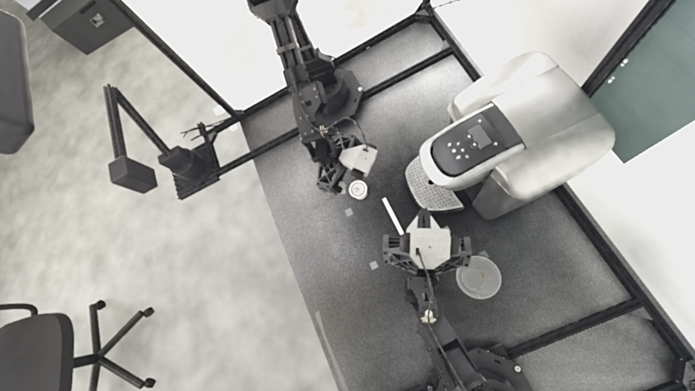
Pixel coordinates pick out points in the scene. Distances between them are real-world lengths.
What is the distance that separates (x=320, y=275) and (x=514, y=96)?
65.1 centimetres

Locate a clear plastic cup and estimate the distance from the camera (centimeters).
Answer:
[468,279], 83.4 centimeters

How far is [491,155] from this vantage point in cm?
57.7

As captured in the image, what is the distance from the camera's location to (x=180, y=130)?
215.4 centimetres

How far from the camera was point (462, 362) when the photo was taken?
44.9 cm

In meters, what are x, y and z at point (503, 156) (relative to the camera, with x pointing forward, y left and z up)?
(0.576, -0.275, 0.070)

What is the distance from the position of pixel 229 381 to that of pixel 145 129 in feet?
4.41

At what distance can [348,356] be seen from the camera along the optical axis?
2.781ft

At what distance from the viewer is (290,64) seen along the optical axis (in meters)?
0.64

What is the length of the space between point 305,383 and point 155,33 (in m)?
1.55

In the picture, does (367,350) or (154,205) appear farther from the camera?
(154,205)

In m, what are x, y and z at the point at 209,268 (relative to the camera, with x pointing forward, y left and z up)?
(1.823, 0.802, -0.424)

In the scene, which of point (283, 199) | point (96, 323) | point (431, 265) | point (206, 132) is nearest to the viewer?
point (431, 265)

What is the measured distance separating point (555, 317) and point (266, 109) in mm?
1040

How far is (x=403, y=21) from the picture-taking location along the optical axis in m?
1.08

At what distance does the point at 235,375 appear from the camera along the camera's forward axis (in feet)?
5.34

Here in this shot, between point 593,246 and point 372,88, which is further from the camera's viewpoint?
point 372,88

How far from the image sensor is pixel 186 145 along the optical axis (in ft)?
6.91
